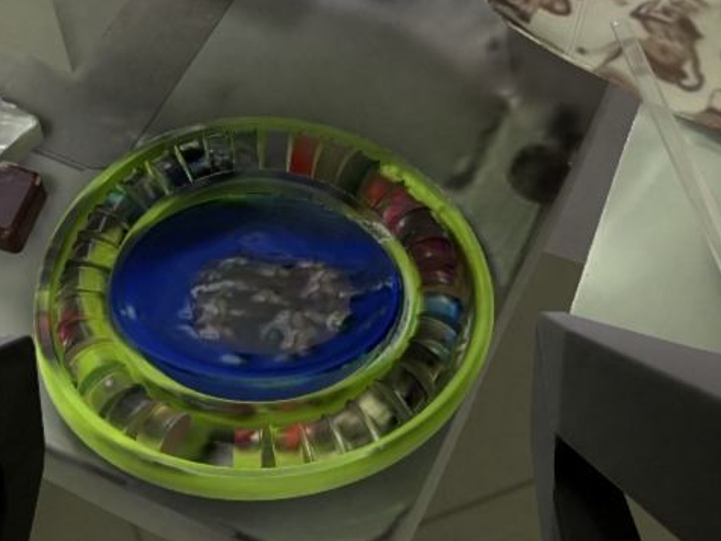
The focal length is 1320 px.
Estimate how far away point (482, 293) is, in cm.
46.8
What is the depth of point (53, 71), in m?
0.551
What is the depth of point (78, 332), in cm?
46.2
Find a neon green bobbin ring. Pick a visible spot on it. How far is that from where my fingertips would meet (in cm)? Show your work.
Where the fingertips would meet: at (284, 387), depth ~ 13.0 cm
Neon green bobbin ring: at (440, 273), depth ~ 47.4 cm
Forward = object depth - fingertip depth = 47.4 - 13.0 = 34.4 cm
Right of the fingertips ~ 3.7 cm
Down from the fingertips ~ -0.1 cm
Total distance = sqrt(forward**2 + right**2 + down**2) = sqrt(34.4**2 + 3.7**2 + (-0.1)**2) = 34.6 cm
